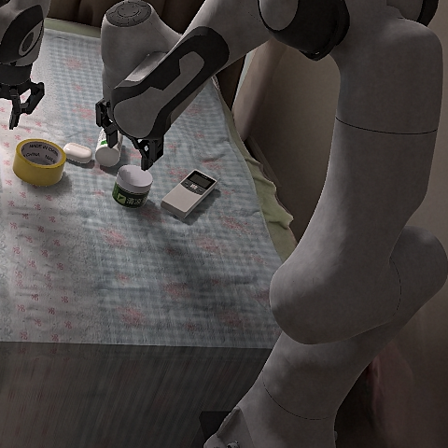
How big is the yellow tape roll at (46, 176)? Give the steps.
True span ~ 9.2 cm
Edge pixels: (14, 156), (63, 167)
Span in the image = sqrt((63 - 14)**2 + (167 - 156)**2) = 50 px
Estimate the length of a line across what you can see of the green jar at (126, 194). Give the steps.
True span ~ 6.5 cm
Edge pixels: (113, 190), (146, 201)
Span in the image = sqrt((146 - 113)**2 + (201 - 190)**2) = 35 px
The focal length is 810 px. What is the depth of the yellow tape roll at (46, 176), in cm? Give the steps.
Distance from the camera = focal length * true span / span in the image = 810 * 9.2 / 50 = 149.0 cm
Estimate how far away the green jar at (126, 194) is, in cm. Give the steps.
Distance from the camera = focal length * true span / span in the image = 810 * 6.5 / 35 = 150.4 cm
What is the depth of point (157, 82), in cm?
111.8
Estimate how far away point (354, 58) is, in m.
0.852
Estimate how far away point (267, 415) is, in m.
1.052
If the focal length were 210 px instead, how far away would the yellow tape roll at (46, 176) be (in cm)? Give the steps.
Distance from the camera = focal length * true span / span in the image = 210 * 9.2 / 50 = 38.6 cm
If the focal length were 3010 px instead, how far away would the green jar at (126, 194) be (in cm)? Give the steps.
Distance from the camera = focal length * true span / span in the image = 3010 * 6.5 / 35 = 559.0 cm
